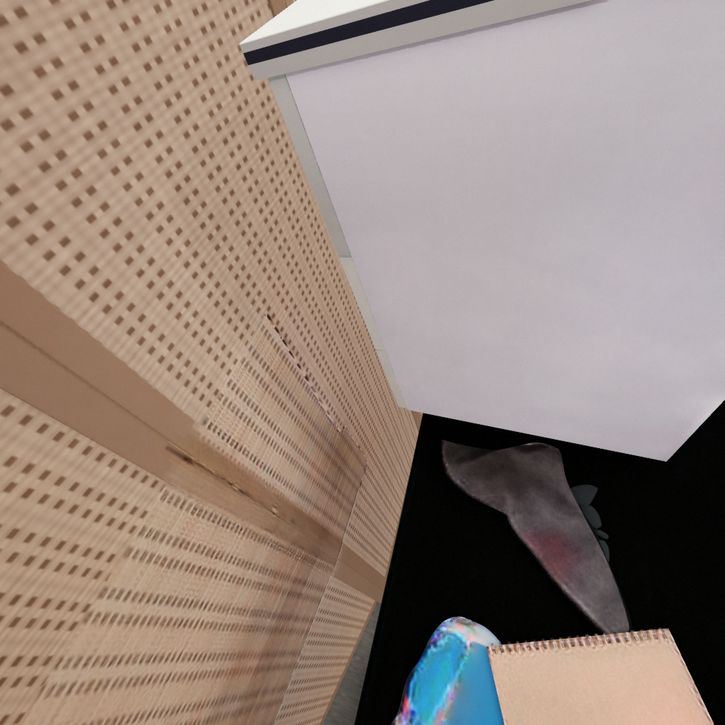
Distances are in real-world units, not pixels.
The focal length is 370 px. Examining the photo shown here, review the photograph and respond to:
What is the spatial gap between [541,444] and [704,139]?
1.501 feet

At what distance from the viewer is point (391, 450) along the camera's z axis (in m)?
1.095

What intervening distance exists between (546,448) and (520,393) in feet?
0.475

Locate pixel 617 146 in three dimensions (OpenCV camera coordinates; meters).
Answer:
(0.163, -0.138, 0.236)

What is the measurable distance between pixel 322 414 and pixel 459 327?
350 millimetres

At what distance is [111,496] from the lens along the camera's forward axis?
360 millimetres

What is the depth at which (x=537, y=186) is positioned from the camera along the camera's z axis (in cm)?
27.3

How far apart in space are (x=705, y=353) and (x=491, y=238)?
22.7cm

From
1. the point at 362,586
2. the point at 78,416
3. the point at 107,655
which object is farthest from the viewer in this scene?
the point at 362,586

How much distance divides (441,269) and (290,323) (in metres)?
0.279

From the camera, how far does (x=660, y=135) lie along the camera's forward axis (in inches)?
8.82

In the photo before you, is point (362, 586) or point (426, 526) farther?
point (362, 586)

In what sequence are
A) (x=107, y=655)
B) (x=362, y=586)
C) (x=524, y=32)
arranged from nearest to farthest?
(x=524, y=32), (x=107, y=655), (x=362, y=586)

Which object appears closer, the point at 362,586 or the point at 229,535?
the point at 229,535

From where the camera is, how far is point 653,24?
0.620ft

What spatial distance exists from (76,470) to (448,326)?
39.6 centimetres

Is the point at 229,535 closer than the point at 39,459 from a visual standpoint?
No

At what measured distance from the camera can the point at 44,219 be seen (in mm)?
280

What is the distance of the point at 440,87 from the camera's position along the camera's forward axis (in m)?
0.244

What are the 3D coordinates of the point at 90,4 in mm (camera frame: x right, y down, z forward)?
(-214, -281, 290)

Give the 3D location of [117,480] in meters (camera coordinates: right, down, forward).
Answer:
(-0.239, 0.115, 0.362)

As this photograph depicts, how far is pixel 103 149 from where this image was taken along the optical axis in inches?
12.22

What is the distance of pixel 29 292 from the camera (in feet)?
0.896
